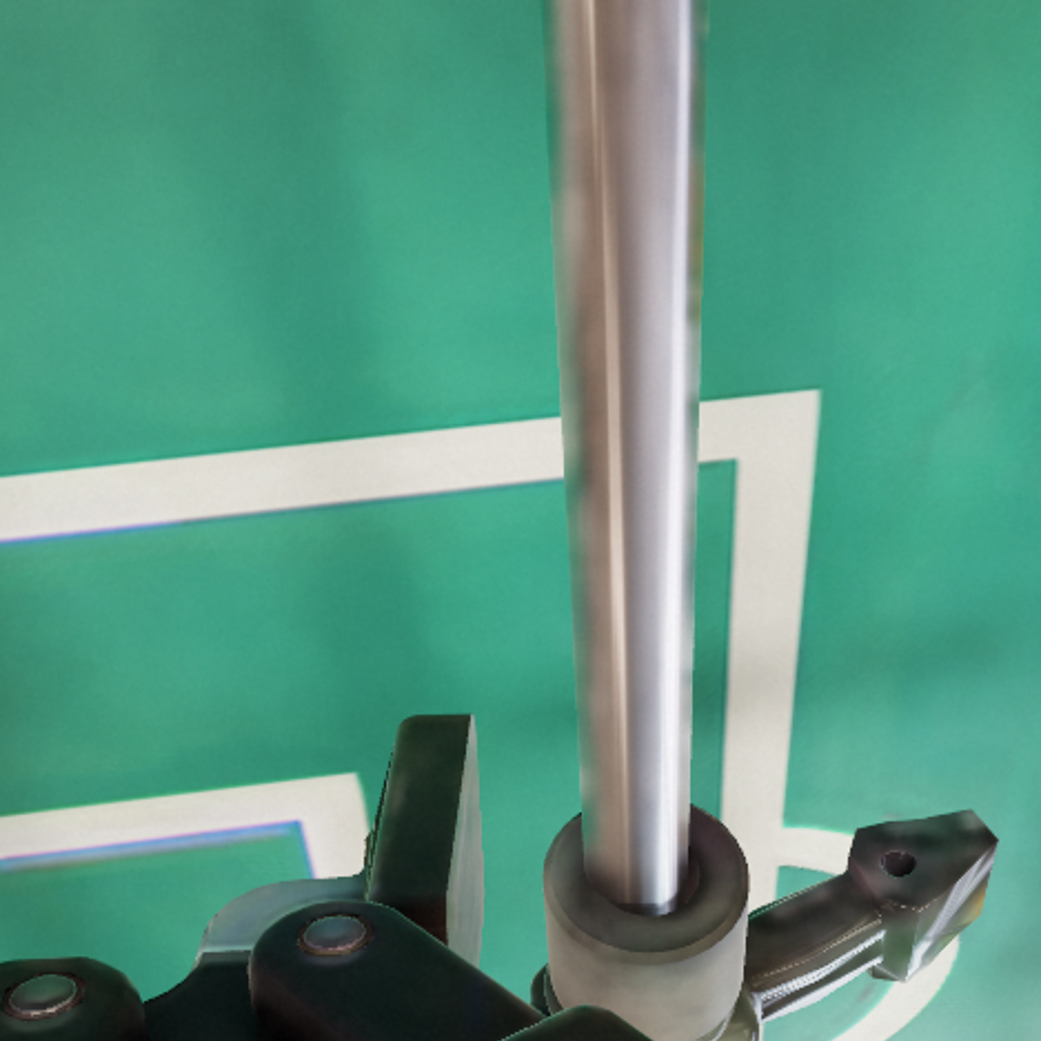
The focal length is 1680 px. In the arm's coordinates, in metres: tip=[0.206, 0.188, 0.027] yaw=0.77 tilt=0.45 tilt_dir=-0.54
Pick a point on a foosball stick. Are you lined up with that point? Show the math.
Foosball stick: at (627, 460)
Going straight down, the gripper lands at: (688, 142)
Gap right in the picture ≈ -0.021 m
Gap up in the picture ≈ 0.010 m (measured in the arm's xy plane; from this camera angle, the point appears below the landing spot)
Picture right, in the arm's axes = (cos(yaw), sin(yaw)) = (cos(0.77), sin(0.77)) = (0.718, 0.696)
Picture up, in the arm's axes = (-sin(yaw), cos(yaw)) = (-0.696, 0.718)
Move = gap right × picture right + gap up × picture up = -0.021 × (0.718, 0.696) + 0.010 × (-0.696, 0.718) = (-0.022, -0.007) m
New position = tip + move = (0.206, 0.188) + (-0.022, -0.007) = (0.184, 0.181) m
Length of the move = √((-0.022)² + (-0.007)²) = 0.023 m
Lined up (within 0.02 m)? 0.023 ≥ 0.02, so no
